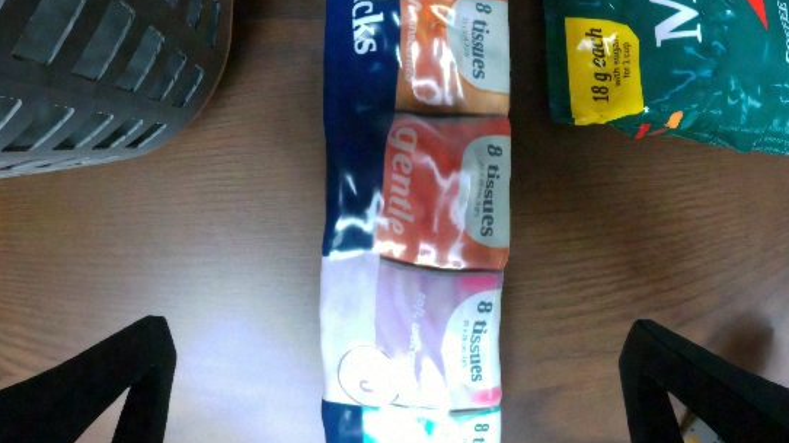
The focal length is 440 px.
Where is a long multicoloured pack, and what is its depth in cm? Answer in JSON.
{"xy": [393, 195], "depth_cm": 15.0}
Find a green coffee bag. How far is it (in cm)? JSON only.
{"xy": [714, 8], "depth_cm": 15.5}
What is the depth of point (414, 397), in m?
0.15
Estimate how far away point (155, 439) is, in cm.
7.5
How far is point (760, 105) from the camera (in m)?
0.17
